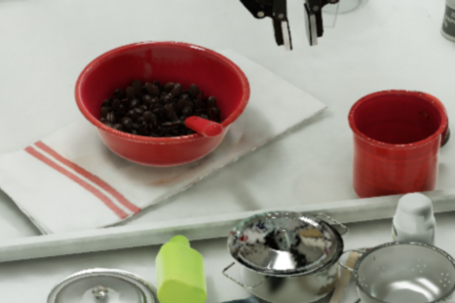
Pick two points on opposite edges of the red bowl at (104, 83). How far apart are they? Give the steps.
Actual span ≈ 15.9 cm
Opposite edges: (75, 103), (247, 103)
Span in pixels = 247 - 75 = 172 px
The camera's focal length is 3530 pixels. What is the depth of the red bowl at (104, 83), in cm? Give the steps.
Distance = focal length · actual span / span in pixels = 3530 · 15.9 / 172 = 326.3 cm
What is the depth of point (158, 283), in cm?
312.2
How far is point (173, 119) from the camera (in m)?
3.334
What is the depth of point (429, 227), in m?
3.182
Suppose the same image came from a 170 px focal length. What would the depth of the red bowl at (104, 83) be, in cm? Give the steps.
Distance = focal length · actual span / span in pixels = 170 · 15.9 / 172 = 15.7 cm
